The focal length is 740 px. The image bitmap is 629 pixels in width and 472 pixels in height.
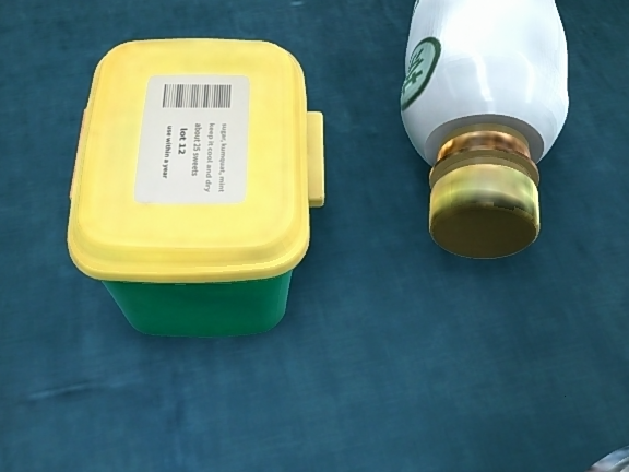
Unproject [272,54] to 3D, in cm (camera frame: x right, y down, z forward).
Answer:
(-1.4, -6.1, 24.8)

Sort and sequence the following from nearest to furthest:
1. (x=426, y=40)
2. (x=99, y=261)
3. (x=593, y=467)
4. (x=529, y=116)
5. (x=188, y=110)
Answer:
(x=593, y=467)
(x=99, y=261)
(x=188, y=110)
(x=529, y=116)
(x=426, y=40)

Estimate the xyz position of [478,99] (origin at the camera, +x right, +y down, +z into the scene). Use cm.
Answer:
(5.8, -4.8, 26.1)

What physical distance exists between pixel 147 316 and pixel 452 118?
0.128m

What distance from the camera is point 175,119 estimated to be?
0.233 m

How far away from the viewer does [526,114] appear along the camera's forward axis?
262 millimetres

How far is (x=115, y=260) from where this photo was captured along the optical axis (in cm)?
21.1

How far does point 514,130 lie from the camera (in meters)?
0.267

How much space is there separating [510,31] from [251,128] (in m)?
0.105

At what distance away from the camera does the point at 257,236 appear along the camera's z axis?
212 mm

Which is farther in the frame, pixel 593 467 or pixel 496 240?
pixel 496 240

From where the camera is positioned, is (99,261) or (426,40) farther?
(426,40)

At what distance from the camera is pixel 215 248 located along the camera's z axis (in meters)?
0.210

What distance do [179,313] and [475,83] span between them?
0.426ft

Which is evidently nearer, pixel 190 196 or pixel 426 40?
pixel 190 196

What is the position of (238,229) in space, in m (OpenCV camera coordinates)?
(-0.022, -0.002, 0.214)

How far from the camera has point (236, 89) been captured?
24.0cm

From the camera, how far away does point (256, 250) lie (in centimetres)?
21.1

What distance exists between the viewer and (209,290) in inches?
9.06

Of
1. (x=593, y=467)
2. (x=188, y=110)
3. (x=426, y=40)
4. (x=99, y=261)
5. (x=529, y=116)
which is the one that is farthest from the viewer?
(x=426, y=40)

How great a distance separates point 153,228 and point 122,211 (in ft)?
0.036
